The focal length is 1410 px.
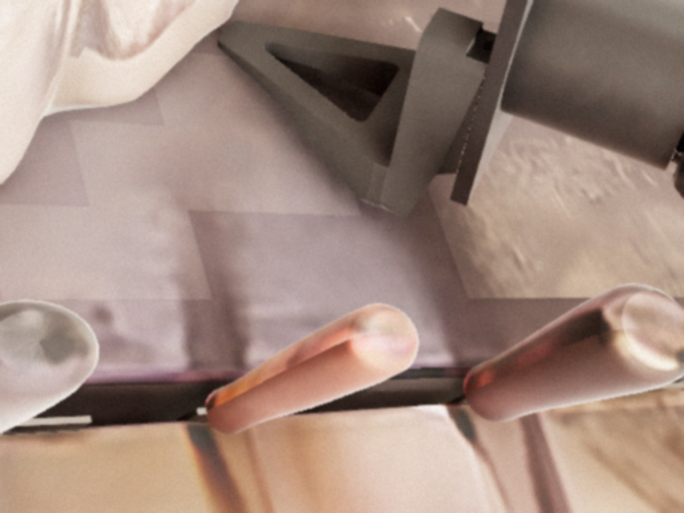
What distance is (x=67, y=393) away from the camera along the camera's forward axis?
0.281 metres

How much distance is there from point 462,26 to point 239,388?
128 mm

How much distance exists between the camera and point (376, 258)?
46.3cm

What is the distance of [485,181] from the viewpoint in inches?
20.11

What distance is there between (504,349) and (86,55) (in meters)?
0.166

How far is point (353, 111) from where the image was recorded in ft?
1.632

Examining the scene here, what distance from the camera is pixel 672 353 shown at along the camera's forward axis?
0.356 m

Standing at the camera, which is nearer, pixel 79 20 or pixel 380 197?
pixel 79 20

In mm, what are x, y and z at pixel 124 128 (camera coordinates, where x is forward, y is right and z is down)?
(442, -68, -40)

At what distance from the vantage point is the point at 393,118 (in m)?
0.469

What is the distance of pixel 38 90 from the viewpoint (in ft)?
1.309

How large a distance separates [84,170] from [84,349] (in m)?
0.157

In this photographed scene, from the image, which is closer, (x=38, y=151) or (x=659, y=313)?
(x=659, y=313)

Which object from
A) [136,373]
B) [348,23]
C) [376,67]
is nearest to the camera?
[136,373]

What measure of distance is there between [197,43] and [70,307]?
123mm

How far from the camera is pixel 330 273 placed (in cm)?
45.0

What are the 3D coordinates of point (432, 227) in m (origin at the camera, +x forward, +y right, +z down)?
(0.484, 0.031, -0.010)

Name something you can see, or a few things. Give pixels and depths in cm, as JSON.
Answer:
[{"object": "brown handled knife", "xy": [625, 349], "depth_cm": 35.0}, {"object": "reddish-pink handled knife", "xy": [345, 354], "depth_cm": 34.4}]
